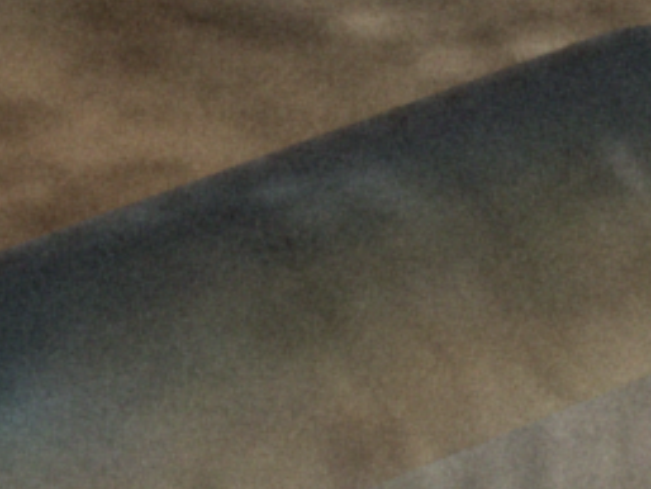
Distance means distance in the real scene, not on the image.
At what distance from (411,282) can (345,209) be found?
1.0cm

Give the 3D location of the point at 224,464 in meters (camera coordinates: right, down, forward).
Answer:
(-0.008, 0.018, 0.387)

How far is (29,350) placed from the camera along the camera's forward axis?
38.9 cm

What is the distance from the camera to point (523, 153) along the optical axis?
16.22 inches

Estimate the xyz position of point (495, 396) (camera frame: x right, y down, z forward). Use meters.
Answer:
(0.015, 0.013, 0.398)

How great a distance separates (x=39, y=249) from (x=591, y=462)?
5.1cm

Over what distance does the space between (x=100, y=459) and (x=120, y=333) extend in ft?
0.043

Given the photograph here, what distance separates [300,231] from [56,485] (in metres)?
0.036

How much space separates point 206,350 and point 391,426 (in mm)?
17

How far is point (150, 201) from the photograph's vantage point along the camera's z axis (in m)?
0.413

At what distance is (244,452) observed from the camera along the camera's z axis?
388mm

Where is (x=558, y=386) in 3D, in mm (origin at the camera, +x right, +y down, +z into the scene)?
(20, 12, 400)

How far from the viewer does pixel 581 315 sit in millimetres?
403

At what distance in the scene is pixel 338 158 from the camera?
41.3 cm

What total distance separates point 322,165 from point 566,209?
0.022 m

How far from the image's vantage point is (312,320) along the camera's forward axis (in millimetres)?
395

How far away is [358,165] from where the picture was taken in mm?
411

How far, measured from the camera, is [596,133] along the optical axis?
1.360 feet
